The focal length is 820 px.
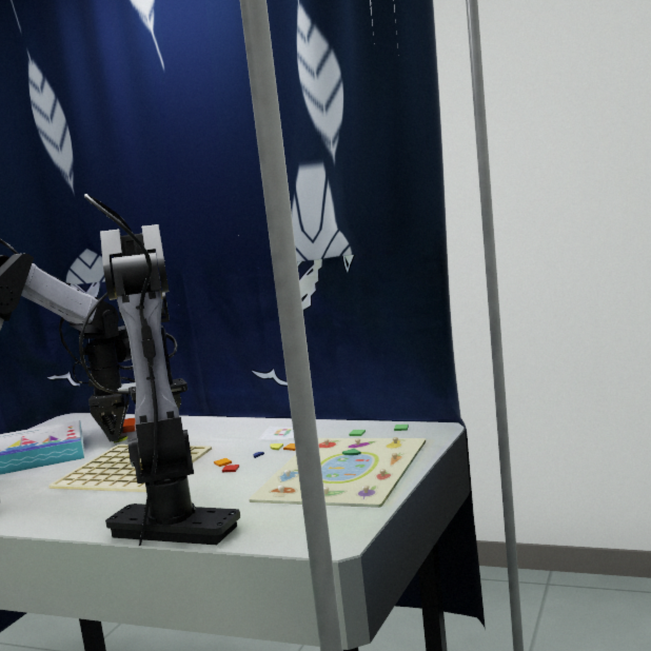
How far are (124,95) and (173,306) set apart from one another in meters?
0.457

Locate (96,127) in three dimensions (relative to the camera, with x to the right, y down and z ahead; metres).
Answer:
(-0.499, -0.430, 1.809)

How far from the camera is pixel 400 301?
5.151 ft

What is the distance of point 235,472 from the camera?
4.792ft

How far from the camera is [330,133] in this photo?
5.155ft

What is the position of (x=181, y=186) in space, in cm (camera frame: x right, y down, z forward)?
(-30.3, -29.2, 174.2)

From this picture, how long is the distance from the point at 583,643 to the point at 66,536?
4.674ft

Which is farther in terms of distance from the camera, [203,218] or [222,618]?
[203,218]

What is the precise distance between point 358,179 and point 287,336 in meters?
0.876

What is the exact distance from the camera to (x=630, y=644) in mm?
2050

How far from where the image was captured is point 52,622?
99.06 inches

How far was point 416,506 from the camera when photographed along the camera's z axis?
4.254ft

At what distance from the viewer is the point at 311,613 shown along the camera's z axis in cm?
110.7

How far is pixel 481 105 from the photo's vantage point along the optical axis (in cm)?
152.3

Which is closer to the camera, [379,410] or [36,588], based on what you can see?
[36,588]

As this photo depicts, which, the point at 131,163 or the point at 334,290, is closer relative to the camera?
the point at 334,290

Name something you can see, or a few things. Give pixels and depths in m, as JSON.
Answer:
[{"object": "peg puzzle board", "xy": [343, 468], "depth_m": 1.402}, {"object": "toy box", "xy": [45, 444], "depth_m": 1.644}]

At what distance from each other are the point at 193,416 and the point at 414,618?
93.1cm
